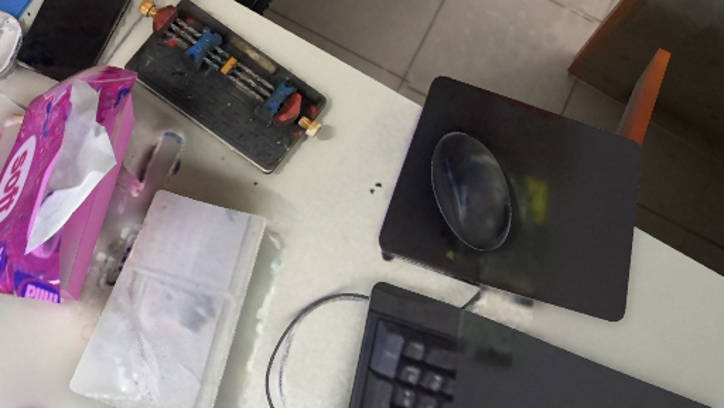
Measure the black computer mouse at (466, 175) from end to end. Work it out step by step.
Actual span ≈ 11.3 cm
Endpoints: (452, 133), (490, 249)
Span in the image = √((490 - 452)² + (249 - 133)²) = 122 px
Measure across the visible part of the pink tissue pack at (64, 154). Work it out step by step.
Actual span ≈ 19.7 cm
Endpoints: (19, 297), (93, 66)
Span in the image = √((93 - 19)² + (297 - 66)²) = 243 px
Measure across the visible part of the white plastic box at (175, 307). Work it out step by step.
Actual span ≈ 10.6 cm
Endpoints: (113, 290), (236, 325)
Span in the image = √((236 - 113)² + (325 - 290)²) = 128 px
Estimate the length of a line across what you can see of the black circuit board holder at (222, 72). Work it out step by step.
Actual span ≈ 16.6 cm
Endpoints: (152, 33), (299, 138)
Span in the image = √((299 - 152)² + (138 - 33)²) = 181 px
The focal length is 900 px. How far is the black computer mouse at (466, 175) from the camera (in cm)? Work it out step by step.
Distance = focal length × actual span / span in the image = 900 × 11.3 / 122 = 83.4 cm
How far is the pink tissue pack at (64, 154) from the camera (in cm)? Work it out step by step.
Distance = focal length × actual span / span in the image = 900 × 19.7 / 243 = 73.0 cm
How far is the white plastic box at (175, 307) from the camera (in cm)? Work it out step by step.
Distance = focal length × actual span / span in the image = 900 × 10.6 / 128 = 74.5 cm
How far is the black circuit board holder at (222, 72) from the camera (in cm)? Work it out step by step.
Distance = focal length × actual span / span in the image = 900 × 16.6 / 181 = 82.5 cm
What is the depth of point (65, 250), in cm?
70.9
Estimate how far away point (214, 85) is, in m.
0.82
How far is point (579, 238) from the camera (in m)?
0.85
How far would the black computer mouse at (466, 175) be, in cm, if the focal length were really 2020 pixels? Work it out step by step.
Distance = focal length × actual span / span in the image = 2020 × 11.3 / 122 = 187.1 cm
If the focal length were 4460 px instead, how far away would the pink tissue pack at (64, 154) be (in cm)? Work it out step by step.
Distance = focal length × actual span / span in the image = 4460 × 19.7 / 243 = 361.6 cm
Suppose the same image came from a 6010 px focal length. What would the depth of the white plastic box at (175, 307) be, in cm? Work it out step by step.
Distance = focal length × actual span / span in the image = 6010 × 10.6 / 128 = 497.7 cm
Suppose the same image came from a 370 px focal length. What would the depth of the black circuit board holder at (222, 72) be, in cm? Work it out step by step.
Distance = focal length × actual span / span in the image = 370 × 16.6 / 181 = 33.9 cm
